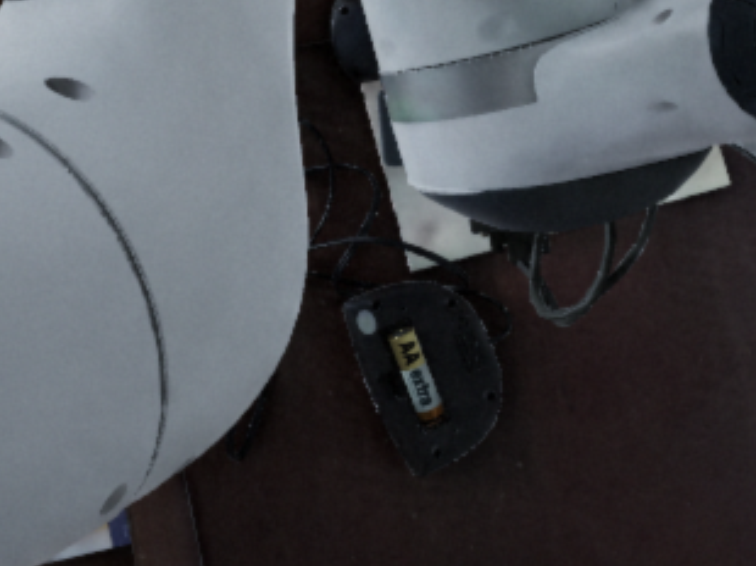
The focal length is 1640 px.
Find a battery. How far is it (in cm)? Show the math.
Pixel: (415, 386)
Endpoints: (399, 329), (433, 419)
Size in pixels = sqrt((433 - 399)^2 + (419 - 329)^2) = 96 px
Real size ≈ 5.2 cm
Depth = focal length * real size / size in pixels = 1640 * 5.2 / 96 = 88.8 cm
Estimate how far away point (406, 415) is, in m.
0.862
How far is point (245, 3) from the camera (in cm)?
42.3
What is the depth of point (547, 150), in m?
0.565
